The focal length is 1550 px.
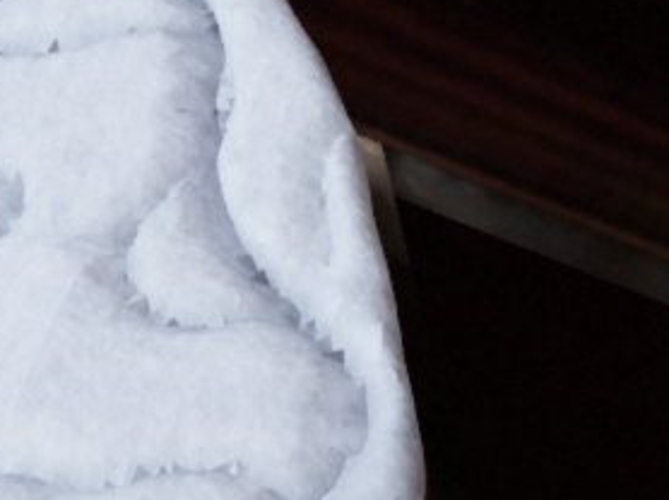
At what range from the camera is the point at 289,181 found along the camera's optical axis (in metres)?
0.387

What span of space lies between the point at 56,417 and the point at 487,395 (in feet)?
1.173

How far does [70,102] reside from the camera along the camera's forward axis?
425 millimetres

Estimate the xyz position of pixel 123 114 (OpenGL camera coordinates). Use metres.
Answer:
(-0.057, 0.037, -0.415)

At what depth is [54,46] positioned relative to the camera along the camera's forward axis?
1.480 ft

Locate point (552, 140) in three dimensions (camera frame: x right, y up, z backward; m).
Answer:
(0.101, 0.051, -0.732)

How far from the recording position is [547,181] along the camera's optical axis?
2.453 feet

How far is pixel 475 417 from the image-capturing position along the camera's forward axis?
2.199 feet

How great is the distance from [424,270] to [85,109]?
1.107 feet

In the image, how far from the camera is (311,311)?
0.374 m

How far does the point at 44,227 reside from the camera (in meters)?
0.398

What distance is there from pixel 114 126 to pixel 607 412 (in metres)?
0.382

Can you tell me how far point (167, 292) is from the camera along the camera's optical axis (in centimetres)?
37.6

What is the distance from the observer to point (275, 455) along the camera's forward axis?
339 mm

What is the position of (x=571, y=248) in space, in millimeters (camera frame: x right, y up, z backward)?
(121, 1, -808)

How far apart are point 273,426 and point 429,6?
370 mm
